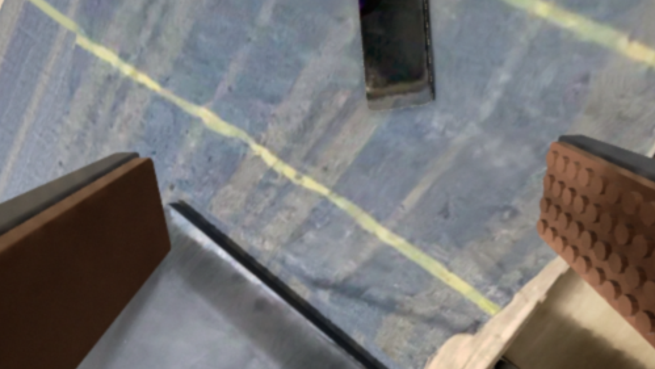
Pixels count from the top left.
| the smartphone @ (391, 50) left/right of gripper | right |
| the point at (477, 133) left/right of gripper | right |
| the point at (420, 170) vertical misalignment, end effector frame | down by 11.6 centimetres |
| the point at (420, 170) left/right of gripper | right |
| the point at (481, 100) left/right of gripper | right |
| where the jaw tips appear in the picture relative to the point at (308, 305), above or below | above |
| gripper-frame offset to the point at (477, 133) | right by 15.7 centimetres; down by 7.1 centimetres; forward by 39.1 centimetres |
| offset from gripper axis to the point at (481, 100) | right by 16.1 centimetres; down by 3.5 centimetres |
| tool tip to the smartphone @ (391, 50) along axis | 43.6 centimetres |
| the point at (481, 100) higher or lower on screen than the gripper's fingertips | higher |
